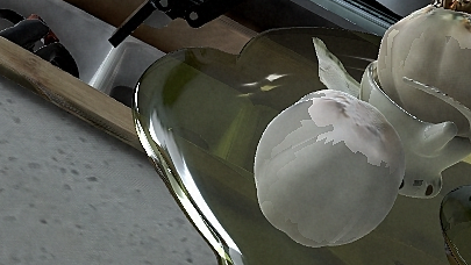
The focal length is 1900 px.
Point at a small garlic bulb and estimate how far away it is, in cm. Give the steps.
Location: (348, 152)
Endpoints: (272, 225), (382, 115)
Size in pixels = sqrt((382 - 272)^2 + (225 - 115)^2) = 156 px
Actual size: about 5.1 cm
Depth = focal length * actual size / size in pixels = 1900 * 5.1 / 156 = 62.1 cm
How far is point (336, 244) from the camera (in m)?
0.622
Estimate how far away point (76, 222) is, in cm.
79.7
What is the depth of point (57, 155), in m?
0.837
